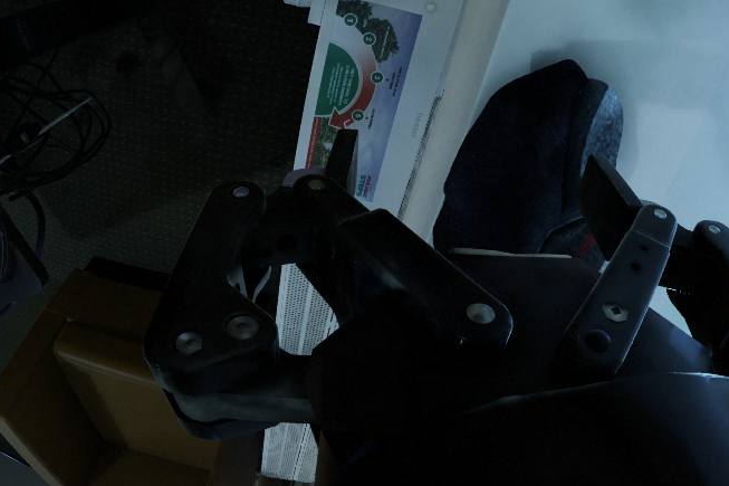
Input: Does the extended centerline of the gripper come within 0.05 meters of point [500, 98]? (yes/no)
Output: yes
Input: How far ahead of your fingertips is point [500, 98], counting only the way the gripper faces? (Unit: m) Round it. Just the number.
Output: 0.07
